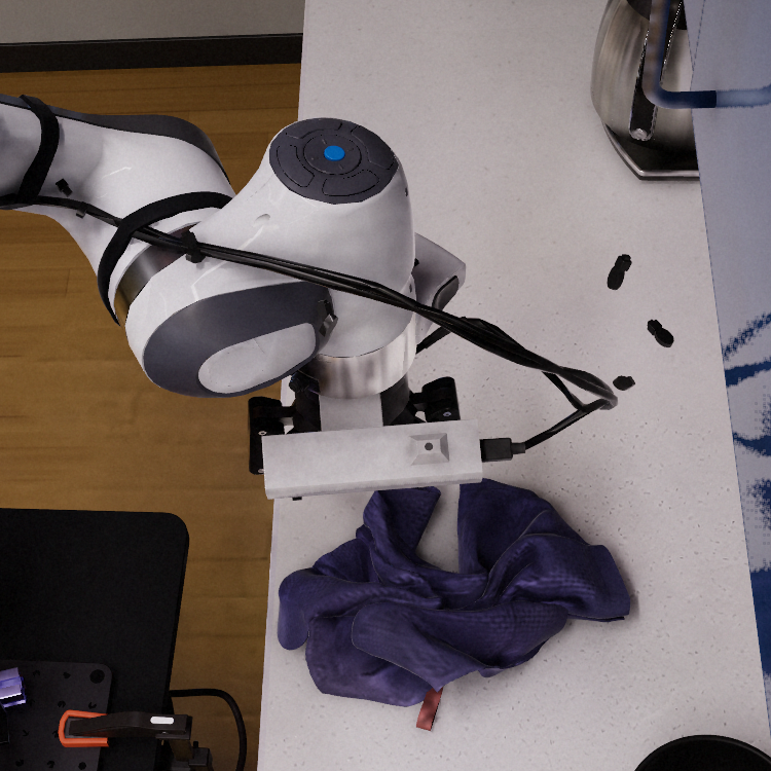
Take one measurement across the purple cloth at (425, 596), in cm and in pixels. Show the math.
Physical span ≈ 22.7 cm
Edges: (306, 664), (563, 519)
Span in the image = sqrt((563 - 306)^2 + (664 - 519)^2) = 295 px
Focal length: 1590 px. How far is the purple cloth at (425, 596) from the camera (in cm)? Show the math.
Distance from the camera = focal length * physical span / span in the image = 1590 * 22.7 / 295 = 122.3 cm
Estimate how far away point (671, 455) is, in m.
1.28
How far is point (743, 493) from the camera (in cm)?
60.2
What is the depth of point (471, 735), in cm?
116.7
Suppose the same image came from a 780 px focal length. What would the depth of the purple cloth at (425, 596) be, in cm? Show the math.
Distance from the camera = focal length * physical span / span in the image = 780 * 22.7 / 295 = 60.0 cm
